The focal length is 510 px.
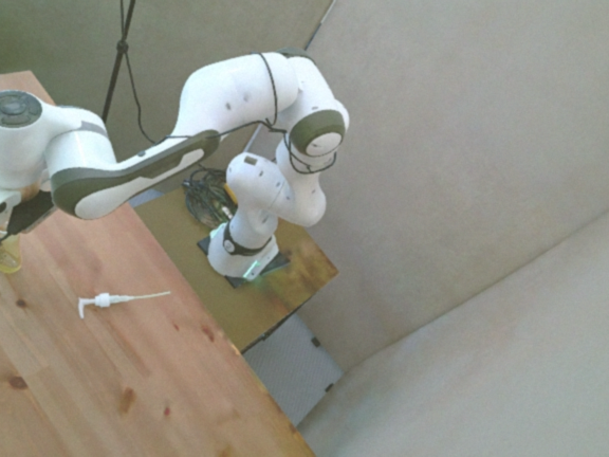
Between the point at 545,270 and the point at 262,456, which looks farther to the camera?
the point at 545,270

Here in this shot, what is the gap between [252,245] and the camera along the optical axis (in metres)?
1.34

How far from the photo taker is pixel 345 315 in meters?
1.97

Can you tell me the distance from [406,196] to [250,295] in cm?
56.8

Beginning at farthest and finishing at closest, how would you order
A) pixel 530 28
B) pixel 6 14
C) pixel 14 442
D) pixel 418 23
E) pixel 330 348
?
pixel 330 348 > pixel 6 14 > pixel 418 23 > pixel 530 28 > pixel 14 442

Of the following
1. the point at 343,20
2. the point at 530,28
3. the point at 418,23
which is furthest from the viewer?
the point at 343,20

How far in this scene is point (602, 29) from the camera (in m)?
1.06

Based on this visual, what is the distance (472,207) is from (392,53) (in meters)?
0.49

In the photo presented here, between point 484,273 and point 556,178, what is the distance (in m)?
0.37

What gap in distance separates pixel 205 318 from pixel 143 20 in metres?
0.95

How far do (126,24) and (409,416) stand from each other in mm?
1120

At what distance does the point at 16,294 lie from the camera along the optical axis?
1.02m

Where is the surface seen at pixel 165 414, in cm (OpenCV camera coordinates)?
(-27.5, 36.9, 102.6)

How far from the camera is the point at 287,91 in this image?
0.84m

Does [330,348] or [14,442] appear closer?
[14,442]

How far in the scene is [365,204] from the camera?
5.532 feet

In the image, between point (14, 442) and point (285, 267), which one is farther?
point (285, 267)

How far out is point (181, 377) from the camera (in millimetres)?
1079

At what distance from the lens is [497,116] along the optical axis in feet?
4.22

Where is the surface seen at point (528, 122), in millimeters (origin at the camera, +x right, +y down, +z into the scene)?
(564, -268, 1241)

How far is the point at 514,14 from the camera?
116.6 centimetres

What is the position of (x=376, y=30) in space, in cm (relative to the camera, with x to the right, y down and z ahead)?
(20.5, -55.7, 141.2)

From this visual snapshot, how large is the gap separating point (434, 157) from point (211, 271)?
2.344ft
